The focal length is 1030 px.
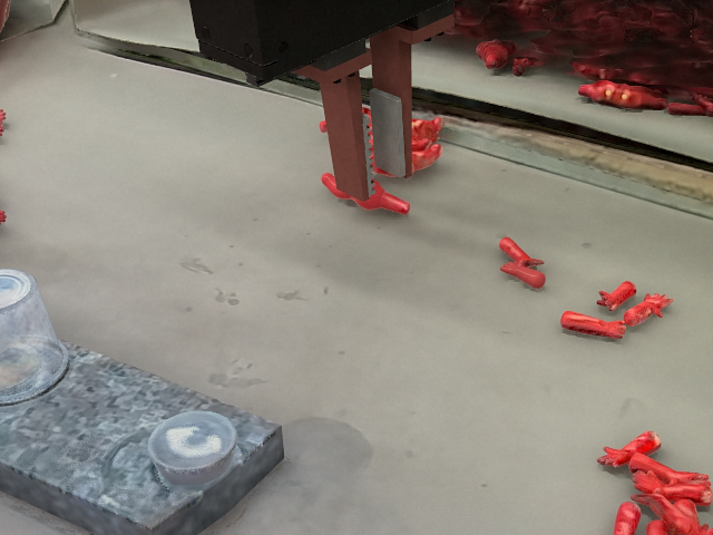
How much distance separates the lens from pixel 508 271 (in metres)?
0.439

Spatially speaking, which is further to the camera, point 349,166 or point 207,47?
point 349,166

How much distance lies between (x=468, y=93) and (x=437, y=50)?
10.7 centimetres

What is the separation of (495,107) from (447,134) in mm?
41

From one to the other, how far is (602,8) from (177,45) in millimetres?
266

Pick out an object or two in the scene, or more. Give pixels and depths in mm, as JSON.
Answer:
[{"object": "small round container", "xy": [211, 447], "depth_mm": 321}, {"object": "clear cup", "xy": [29, 358], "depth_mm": 353}]

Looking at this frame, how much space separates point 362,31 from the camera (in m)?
0.414

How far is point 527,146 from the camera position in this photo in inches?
20.95

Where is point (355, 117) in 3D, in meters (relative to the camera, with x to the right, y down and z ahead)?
(0.000, -0.065, 0.448)

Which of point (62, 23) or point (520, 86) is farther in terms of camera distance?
point (62, 23)

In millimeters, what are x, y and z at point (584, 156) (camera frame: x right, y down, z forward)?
(114, -55, 514)

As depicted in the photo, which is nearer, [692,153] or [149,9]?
[692,153]

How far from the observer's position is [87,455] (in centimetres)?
33.3

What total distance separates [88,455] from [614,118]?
1.078ft

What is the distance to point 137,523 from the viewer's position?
1.010 ft

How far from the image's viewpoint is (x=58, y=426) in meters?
0.345

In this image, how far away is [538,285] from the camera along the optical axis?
430 mm

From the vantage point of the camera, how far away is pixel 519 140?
53.4cm
